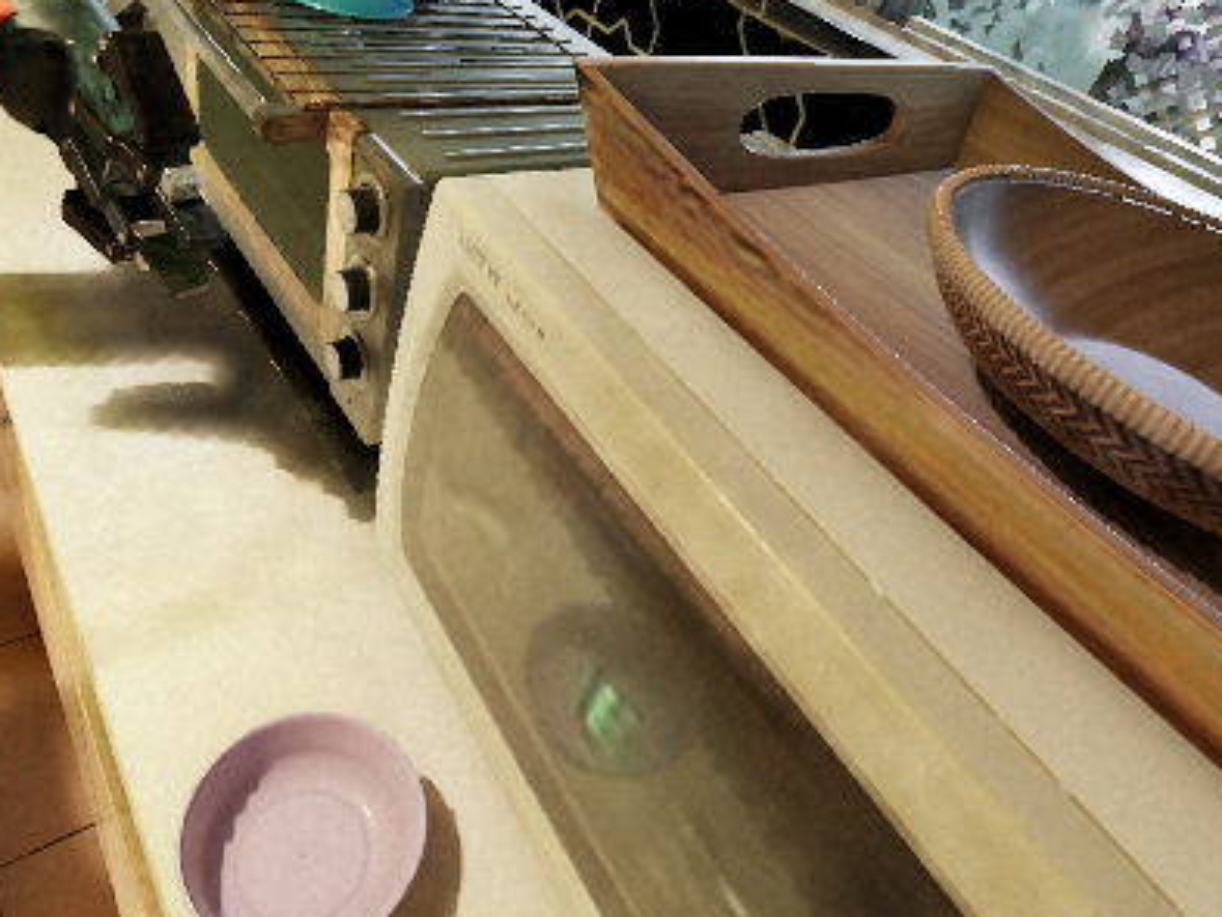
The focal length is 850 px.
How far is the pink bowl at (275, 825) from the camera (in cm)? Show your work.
True size ≈ 11.7 cm
Opposite edges: (178, 833), (425, 833)
Size in pixels = 425 - 178 = 247 px
Depth = focal length × true size / size in pixels = 850 × 11.7 / 247 = 40.3 cm
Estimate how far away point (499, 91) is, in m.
0.648
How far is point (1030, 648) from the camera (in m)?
0.260
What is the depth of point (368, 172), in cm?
53.7
